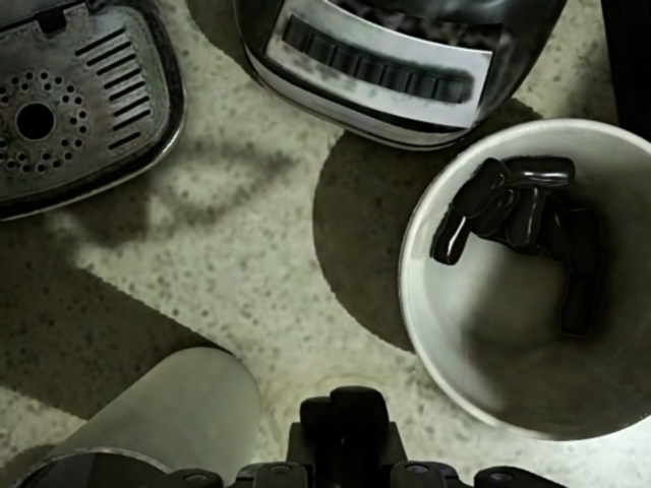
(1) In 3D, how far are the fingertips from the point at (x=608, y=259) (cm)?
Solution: 25.5 centimetres
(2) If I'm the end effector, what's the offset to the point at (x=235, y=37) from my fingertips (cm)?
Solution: 5.8 centimetres left / 17.9 centimetres up / 20.5 centimetres forward
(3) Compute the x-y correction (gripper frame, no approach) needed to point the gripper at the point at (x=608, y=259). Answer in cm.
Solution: 15.9 centimetres right / 4.8 centimetres up
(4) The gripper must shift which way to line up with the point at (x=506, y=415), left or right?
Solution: right
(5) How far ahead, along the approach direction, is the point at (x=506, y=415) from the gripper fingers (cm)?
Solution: 13.9 centimetres
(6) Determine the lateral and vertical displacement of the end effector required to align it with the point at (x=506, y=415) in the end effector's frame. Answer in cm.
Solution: 8.5 centimetres right / 2.7 centimetres down
